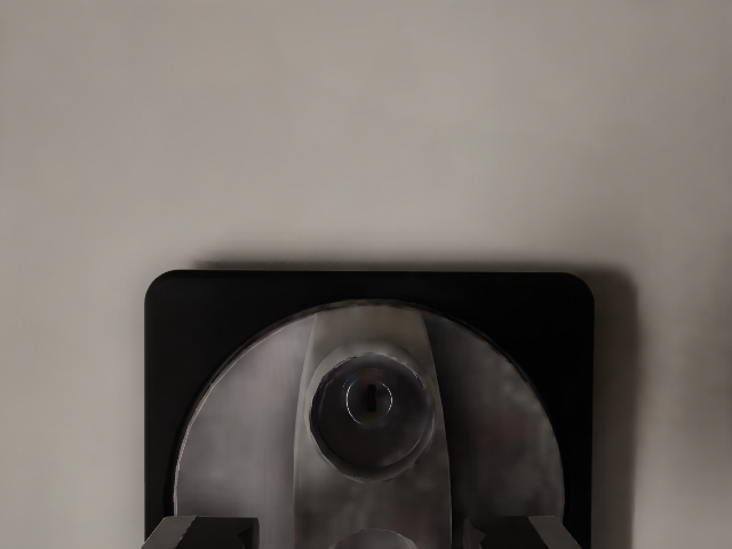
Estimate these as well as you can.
The camera sees the point at (557, 292) at a depth of 94 millimeters.
The range from the camera to the point at (81, 395) is 96 millimeters.
A string stretched from the point at (38, 323) to the point at (419, 418) would measure 76 millimeters.
Looking through the camera, the point at (419, 418) is about 82 millimeters away.
